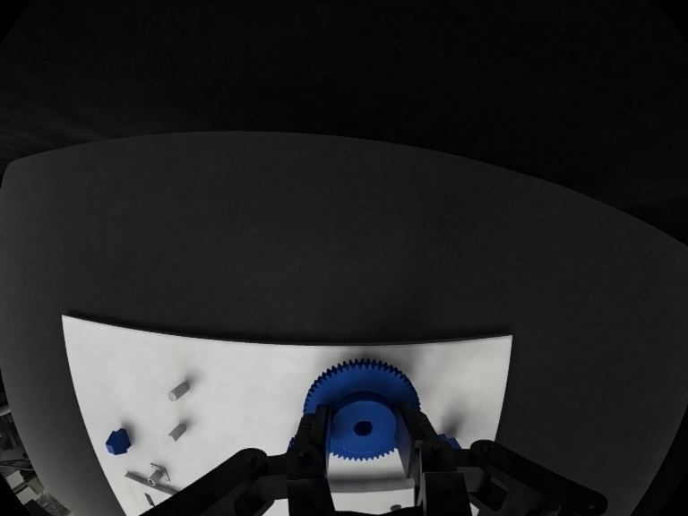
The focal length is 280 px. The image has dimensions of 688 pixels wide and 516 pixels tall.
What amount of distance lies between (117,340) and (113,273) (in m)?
0.054

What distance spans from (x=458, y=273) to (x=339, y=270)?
0.253 feet

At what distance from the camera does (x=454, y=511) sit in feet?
0.151

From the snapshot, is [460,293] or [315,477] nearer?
[315,477]

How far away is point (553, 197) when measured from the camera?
0.569ft

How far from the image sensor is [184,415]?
6.39 inches

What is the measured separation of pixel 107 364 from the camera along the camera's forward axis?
16.3 cm

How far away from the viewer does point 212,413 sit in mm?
162

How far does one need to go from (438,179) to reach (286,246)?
10.9 centimetres

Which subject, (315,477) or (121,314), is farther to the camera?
(121,314)

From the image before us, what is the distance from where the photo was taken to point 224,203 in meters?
0.173

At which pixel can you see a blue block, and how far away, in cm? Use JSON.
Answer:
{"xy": [113, 442], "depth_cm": 14.0}

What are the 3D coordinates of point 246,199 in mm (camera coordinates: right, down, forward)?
(-64, -38, 173)

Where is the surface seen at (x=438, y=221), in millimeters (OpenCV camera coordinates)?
(61, -23, 173)

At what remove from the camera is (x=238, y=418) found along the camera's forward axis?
16.2cm

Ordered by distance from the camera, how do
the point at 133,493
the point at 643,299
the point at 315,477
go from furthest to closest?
the point at 643,299
the point at 133,493
the point at 315,477

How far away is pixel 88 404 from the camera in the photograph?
0.530 ft

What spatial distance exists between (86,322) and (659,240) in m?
0.596
